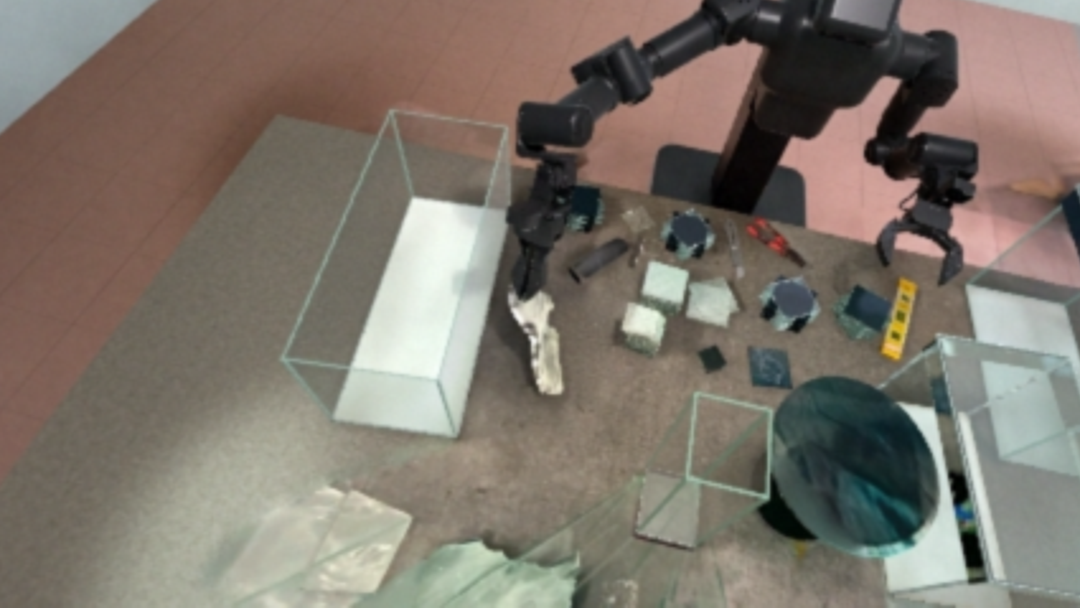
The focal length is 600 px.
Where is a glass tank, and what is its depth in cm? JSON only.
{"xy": [402, 268], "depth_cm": 138.6}
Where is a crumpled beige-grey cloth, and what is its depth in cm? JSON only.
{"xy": [542, 352], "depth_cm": 122.9}
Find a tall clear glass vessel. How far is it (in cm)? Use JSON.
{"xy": [684, 471], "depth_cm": 78.9}
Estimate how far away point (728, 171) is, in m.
1.954
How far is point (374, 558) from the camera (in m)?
1.051
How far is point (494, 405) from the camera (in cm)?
123.1
